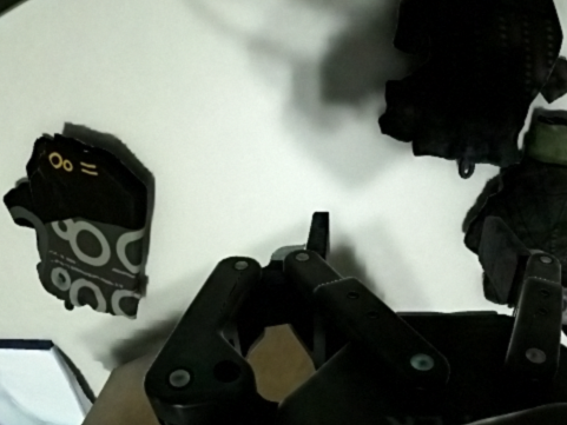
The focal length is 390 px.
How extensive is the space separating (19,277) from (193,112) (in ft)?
0.95

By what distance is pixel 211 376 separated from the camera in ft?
0.24

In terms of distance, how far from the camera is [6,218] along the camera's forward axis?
1.096ft

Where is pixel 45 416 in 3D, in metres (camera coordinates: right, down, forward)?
(-0.397, 0.325, 0.491)

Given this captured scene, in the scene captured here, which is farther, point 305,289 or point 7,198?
point 7,198

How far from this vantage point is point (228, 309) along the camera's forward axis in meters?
0.10

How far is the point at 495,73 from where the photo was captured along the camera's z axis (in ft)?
0.68

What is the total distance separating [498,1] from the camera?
18.5 centimetres

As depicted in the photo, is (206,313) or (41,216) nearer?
(206,313)

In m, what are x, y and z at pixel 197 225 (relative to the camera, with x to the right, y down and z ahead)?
(-0.069, 0.010, 0.307)

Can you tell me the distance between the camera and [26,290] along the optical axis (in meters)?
0.37

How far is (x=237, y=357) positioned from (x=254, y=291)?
0.114 feet

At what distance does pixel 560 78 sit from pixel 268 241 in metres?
0.25

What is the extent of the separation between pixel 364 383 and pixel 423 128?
20.6cm

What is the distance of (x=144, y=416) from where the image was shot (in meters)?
0.26

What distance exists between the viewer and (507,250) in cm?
12.7

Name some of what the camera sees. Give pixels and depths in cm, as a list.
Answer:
- glove (67, 190): 27.6 cm
- white dustpan (41, 382): 44.4 cm

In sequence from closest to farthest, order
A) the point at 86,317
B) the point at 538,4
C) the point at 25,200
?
the point at 538,4, the point at 25,200, the point at 86,317
